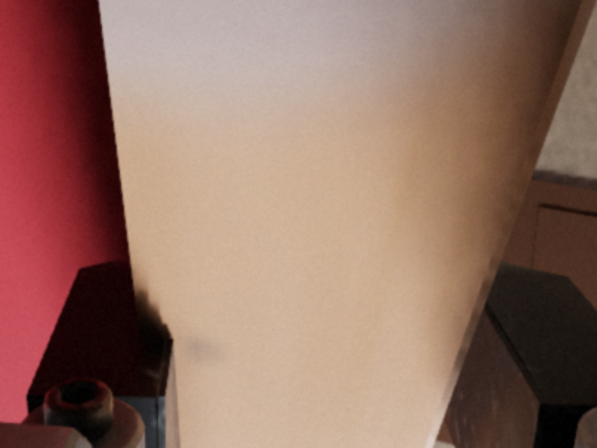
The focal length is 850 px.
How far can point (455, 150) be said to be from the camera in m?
0.063

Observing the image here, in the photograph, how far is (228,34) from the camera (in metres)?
0.056

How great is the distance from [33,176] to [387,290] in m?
0.083

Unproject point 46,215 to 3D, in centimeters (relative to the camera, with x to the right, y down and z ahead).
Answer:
(-4.4, -0.1, 14.6)

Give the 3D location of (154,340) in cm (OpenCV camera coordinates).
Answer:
(-1.4, 1.1, 8.2)

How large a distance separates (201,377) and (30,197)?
69 millimetres

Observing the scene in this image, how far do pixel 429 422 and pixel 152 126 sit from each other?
1.90 inches

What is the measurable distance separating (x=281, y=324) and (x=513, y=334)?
2.4cm

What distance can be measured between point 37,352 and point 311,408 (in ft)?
0.335

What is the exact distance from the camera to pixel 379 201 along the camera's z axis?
0.067 meters

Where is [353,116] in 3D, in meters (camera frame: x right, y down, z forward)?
(0.004, -0.008, 0.061)

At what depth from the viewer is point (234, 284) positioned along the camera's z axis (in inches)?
2.98

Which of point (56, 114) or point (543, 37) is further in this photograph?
point (56, 114)

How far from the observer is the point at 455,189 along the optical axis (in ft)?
0.218

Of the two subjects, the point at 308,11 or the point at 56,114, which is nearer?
the point at 308,11

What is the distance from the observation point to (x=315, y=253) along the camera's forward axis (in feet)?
0.237

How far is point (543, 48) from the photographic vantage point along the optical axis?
5.6cm

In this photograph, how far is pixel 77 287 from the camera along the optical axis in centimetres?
9.1

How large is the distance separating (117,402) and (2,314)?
0.107 m

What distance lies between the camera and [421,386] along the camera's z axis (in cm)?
8.7

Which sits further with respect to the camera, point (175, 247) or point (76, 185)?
point (76, 185)
